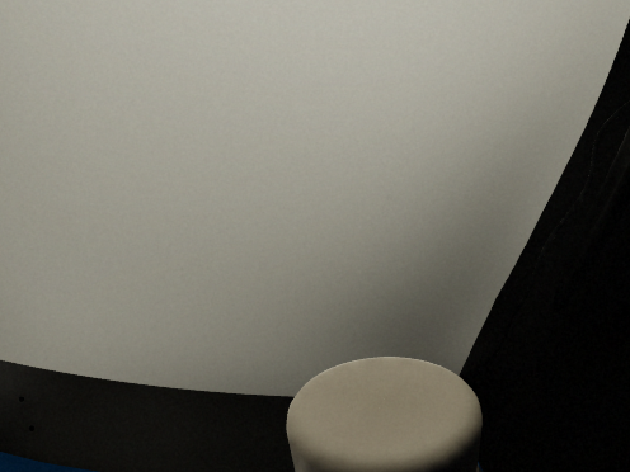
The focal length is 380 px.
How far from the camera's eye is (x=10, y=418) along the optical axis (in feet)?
0.602

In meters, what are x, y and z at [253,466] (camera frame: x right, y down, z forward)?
(-0.048, 0.153, 0.223)

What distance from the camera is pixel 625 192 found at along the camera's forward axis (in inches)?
8.77

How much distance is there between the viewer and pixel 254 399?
27.5cm

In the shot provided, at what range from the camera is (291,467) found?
0.753 feet

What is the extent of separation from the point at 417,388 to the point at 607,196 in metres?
0.278

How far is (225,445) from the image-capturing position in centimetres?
23.1

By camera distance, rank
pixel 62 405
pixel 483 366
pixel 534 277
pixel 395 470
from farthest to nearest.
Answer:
pixel 483 366, pixel 534 277, pixel 62 405, pixel 395 470

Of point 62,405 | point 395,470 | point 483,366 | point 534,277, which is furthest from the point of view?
point 483,366

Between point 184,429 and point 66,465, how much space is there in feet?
0.295

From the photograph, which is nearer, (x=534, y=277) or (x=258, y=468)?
(x=258, y=468)

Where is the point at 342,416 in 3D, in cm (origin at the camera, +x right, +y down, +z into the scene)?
(0.4, 3.3, 6.4)

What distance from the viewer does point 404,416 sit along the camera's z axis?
0.200 feet

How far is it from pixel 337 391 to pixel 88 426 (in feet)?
0.755

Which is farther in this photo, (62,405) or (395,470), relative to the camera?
(62,405)

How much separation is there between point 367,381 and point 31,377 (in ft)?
0.909

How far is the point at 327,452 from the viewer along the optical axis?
0.180 ft

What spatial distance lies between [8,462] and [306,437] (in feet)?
0.794

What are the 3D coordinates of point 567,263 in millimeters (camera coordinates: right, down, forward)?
(237, 21, 303)

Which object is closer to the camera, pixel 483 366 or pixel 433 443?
pixel 433 443

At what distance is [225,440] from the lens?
0.234m

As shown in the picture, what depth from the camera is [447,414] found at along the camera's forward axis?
0.060m
